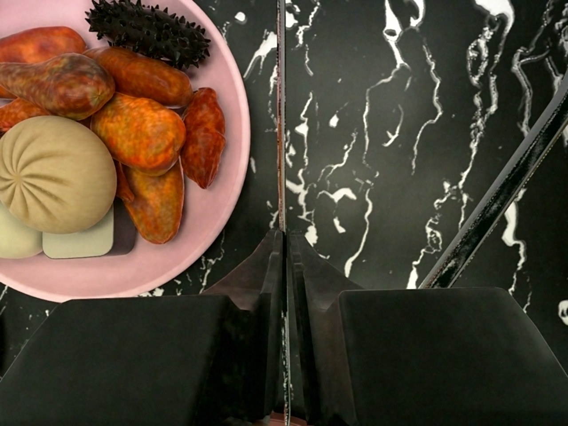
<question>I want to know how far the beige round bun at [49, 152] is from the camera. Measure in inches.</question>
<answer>5.5 inches or so.</answer>
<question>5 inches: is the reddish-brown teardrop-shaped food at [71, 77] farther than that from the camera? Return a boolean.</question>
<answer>True</answer>
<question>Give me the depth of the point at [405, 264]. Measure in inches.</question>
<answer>8.0 inches, roughly.</answer>
